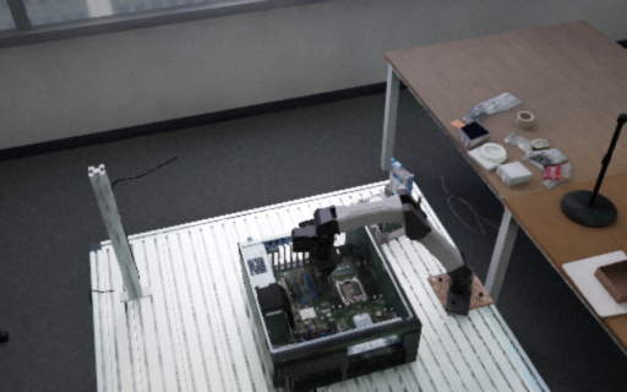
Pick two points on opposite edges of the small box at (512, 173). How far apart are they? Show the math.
True span ≈ 11.3 cm
Edges: (499, 176), (527, 170)
Span in pixels = sqrt((527 - 499)^2 + (176 - 170)^2) = 29 px
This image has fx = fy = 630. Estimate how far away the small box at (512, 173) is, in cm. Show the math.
Depth = focal length * true span / span in pixels = 630 * 11.3 / 29 = 245.5 cm
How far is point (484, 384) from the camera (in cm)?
174.8
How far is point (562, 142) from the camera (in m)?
2.679
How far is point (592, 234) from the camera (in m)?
2.274
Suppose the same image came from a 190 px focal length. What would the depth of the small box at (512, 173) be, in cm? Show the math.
Depth = focal length * true span / span in pixels = 190 * 11.3 / 29 = 74.0 cm
